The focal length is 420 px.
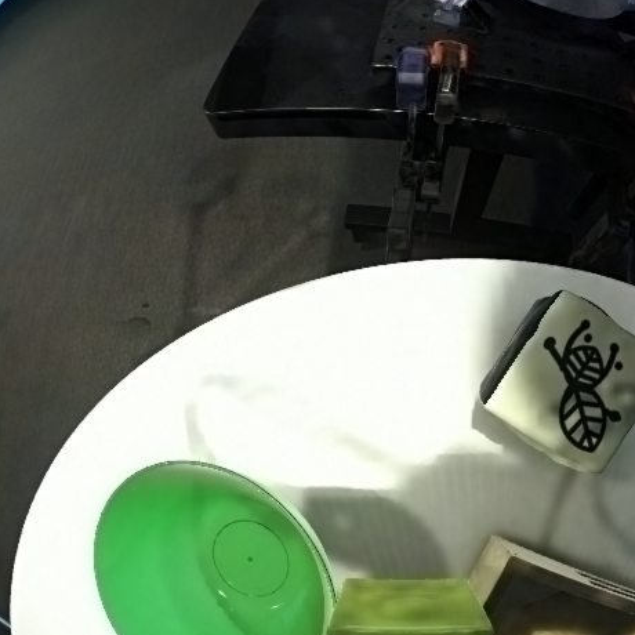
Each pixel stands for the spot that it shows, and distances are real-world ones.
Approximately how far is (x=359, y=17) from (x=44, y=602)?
64.9cm

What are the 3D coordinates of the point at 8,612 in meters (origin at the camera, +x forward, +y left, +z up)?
(1.039, 1.306, -1.063)

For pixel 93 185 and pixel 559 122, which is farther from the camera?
pixel 93 185

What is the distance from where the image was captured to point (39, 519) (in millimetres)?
304

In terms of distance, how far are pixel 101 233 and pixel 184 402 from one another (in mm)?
1301

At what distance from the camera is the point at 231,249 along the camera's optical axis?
3.960ft

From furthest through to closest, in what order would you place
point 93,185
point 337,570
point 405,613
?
1. point 93,185
2. point 337,570
3. point 405,613

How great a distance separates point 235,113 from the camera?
33.2cm

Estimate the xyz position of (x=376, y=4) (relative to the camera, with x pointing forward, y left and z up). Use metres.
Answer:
(0.351, -0.043, 0.331)

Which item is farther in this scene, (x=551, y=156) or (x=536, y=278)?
(x=551, y=156)

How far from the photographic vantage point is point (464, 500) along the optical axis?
9.56 inches

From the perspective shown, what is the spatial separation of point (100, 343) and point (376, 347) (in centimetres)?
119.5

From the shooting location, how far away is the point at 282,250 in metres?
1.171

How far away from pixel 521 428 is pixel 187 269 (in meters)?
1.166

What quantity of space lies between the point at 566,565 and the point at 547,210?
1.098m

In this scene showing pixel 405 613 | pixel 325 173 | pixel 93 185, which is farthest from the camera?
pixel 93 185

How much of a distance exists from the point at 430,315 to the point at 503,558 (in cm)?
16.8

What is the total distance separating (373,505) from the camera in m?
0.254

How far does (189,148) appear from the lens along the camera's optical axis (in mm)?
1374

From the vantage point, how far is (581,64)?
0.276 meters

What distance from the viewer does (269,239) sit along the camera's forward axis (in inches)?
46.84

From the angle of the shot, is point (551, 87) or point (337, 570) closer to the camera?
point (337, 570)

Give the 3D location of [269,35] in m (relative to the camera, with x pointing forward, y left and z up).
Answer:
(0.359, 0.061, 0.288)
